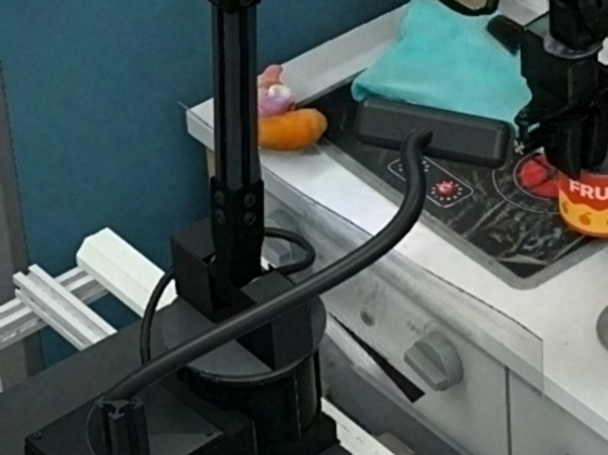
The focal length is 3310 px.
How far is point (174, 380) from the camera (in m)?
2.129
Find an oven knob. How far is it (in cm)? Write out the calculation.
Position in the image: (447, 374)
Edge pixels: (416, 340), (460, 383)
Apparent span = sqrt((460 - 416)^2 + (383 - 340)^2) = 62 px
Actual span: about 4.3 cm
Distance = focal length * actual span / apparent span = 3310 * 4.3 / 62 = 229.6 cm
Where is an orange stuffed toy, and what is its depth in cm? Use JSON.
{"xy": [279, 119], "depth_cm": 240.0}
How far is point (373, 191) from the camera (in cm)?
237.5
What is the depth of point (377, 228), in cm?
234.1
